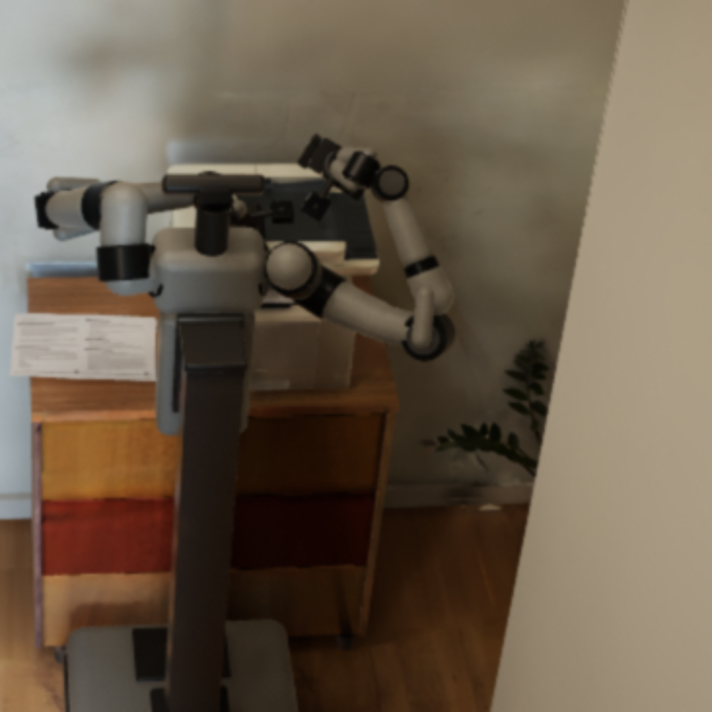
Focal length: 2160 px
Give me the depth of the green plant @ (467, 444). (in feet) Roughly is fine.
17 feet.
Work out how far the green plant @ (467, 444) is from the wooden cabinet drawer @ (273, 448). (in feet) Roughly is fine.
2 feet.
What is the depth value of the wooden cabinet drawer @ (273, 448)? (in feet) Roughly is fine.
15 feet.
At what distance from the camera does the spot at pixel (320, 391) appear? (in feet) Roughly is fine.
15 feet.
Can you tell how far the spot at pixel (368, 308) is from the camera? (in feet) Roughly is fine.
13 feet.
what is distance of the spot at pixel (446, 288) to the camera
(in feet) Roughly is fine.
13 feet.
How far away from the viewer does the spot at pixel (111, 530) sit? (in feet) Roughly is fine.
15 feet.
